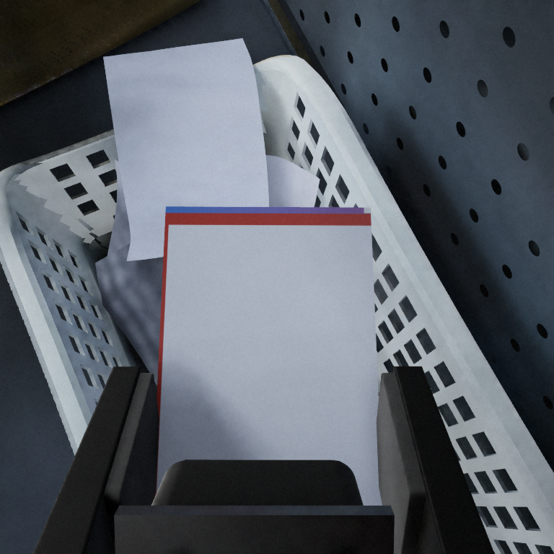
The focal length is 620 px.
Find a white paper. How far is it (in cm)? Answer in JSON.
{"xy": [190, 121], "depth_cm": 23.4}
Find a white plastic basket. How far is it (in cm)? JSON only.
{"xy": [535, 489], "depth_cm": 17.7}
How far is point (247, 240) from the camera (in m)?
0.164
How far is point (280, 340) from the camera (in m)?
0.158
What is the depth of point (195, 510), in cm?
6.1
